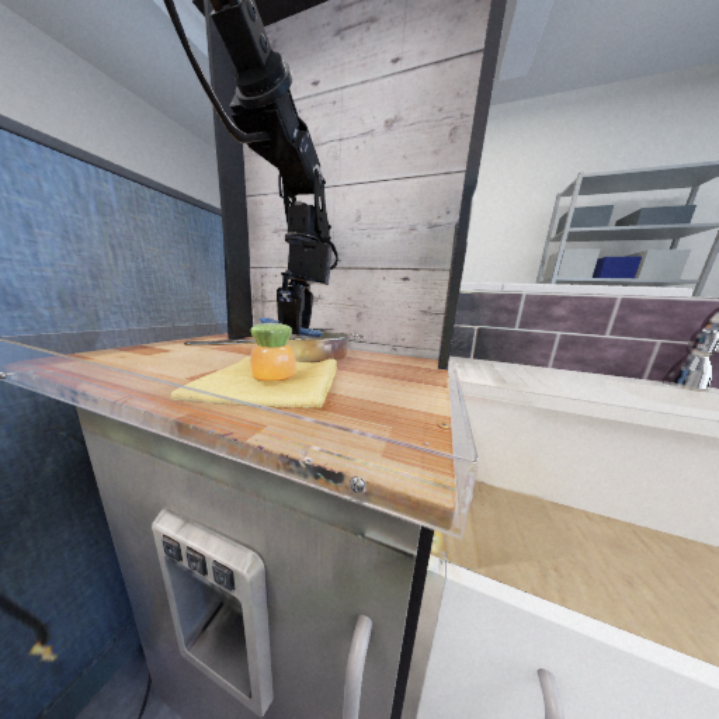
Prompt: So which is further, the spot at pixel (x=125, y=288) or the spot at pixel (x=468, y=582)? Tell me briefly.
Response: The spot at pixel (x=125, y=288) is the more distant one.

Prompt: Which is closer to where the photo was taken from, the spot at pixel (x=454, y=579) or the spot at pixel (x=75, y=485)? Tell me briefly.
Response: It looks like the spot at pixel (x=454, y=579) is nearer.

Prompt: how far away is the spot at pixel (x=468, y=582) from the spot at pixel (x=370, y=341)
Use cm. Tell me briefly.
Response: I'd say 27.1 cm.

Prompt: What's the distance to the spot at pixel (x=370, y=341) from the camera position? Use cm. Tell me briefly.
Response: It's about 34.9 cm away.

